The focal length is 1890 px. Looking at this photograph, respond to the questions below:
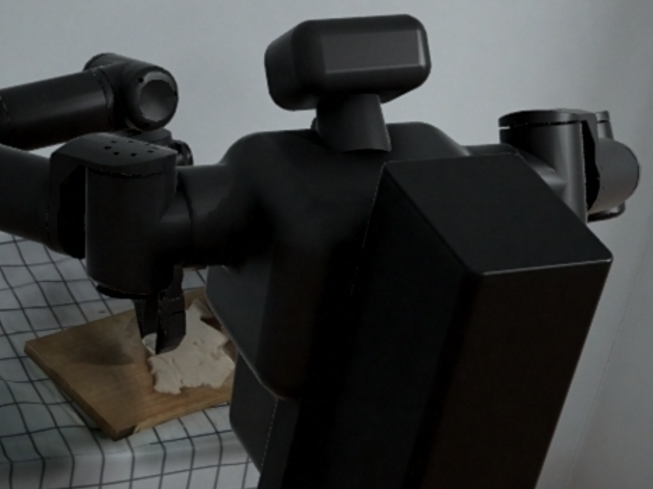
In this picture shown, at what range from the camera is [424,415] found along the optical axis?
166.0 centimetres

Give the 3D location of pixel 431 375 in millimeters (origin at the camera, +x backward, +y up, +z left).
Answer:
(-1642, -114, -91)

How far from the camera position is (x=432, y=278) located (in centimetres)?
162.6

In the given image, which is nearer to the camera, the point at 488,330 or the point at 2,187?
the point at 488,330

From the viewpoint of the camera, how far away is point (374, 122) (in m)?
1.873

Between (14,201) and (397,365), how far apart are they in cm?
42.7

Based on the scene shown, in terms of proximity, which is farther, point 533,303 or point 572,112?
point 572,112

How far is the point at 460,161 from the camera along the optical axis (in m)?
1.726

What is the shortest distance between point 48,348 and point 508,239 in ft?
2.899

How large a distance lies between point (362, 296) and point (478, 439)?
0.170 metres

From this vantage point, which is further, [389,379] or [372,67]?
[372,67]

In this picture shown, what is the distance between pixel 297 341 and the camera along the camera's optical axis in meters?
1.793

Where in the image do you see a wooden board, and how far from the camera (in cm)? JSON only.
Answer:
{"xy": [91, 369], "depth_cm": 232.3}

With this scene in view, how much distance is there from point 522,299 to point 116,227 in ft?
1.325

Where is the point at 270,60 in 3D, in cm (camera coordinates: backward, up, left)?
(-190.1, 18.5, 5.6)

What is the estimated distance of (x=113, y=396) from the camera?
7.504ft

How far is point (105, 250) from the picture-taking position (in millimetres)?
1787

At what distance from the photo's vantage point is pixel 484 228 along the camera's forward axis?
1.635m
